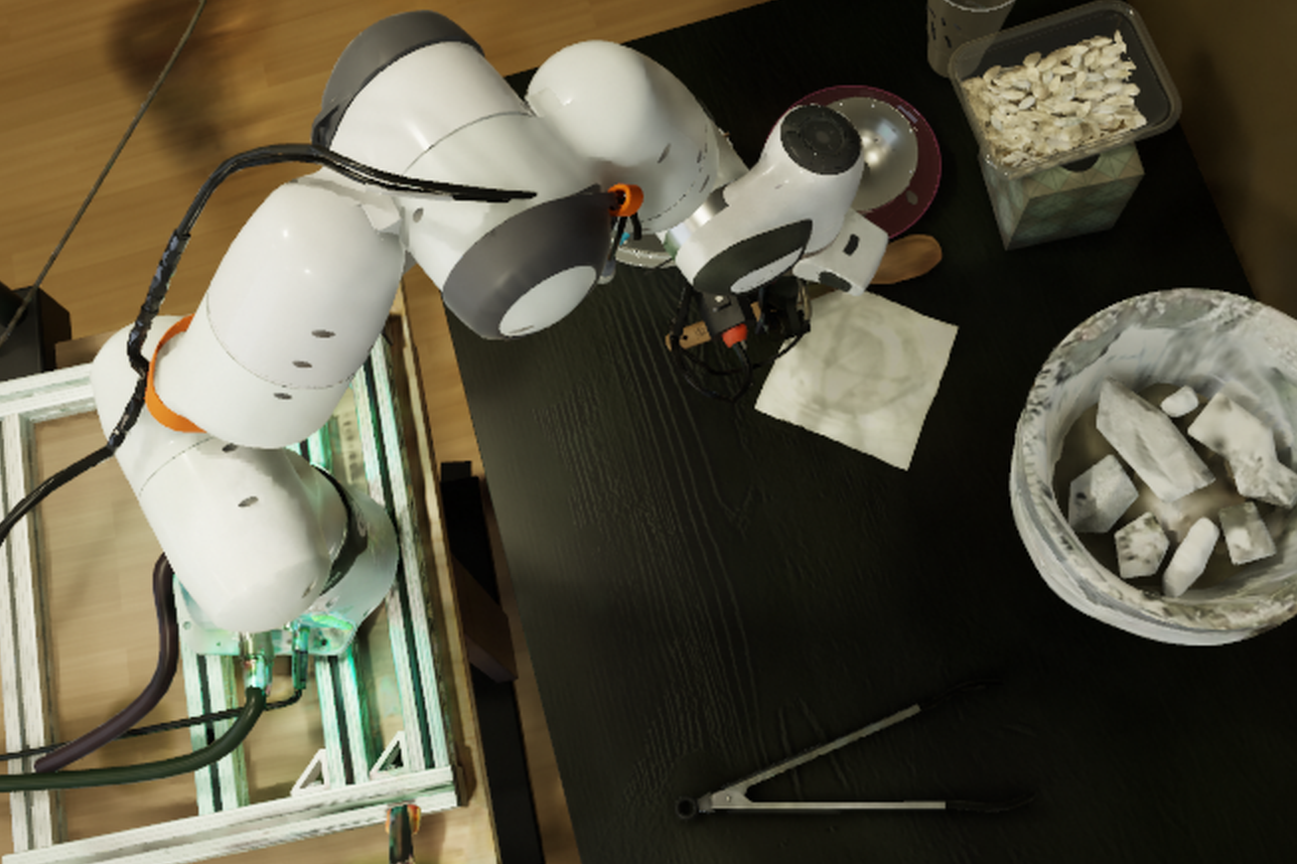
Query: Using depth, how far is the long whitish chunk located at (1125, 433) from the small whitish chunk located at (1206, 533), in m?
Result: Around 0.10 m.
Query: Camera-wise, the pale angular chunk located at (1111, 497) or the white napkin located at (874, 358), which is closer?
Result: The pale angular chunk.
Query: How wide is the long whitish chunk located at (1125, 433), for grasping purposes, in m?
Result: Around 0.05 m.
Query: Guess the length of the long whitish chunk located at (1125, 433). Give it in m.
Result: Around 0.11 m.
